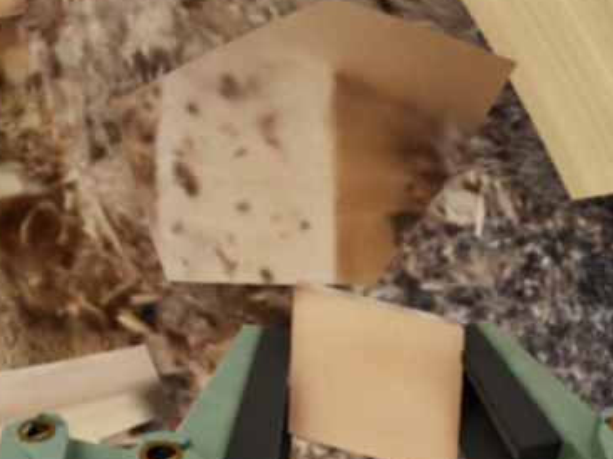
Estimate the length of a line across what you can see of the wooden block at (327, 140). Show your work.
True size ≈ 16.3 cm
Edge pixels: (274, 20), (385, 269)
Apparent size = √((385 − 274)² + (269 − 20)²) = 273 px
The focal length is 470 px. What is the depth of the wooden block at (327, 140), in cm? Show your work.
Distance from the camera = focal length × true size ÷ apparent size = 470 × 16.3 ÷ 273 = 28.1 cm
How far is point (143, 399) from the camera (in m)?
0.257
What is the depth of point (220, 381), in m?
0.079
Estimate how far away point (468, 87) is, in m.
0.274
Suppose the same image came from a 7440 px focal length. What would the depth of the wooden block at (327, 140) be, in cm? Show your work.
Distance from the camera = focal length × true size ÷ apparent size = 7440 × 16.3 ÷ 273 = 444.2 cm
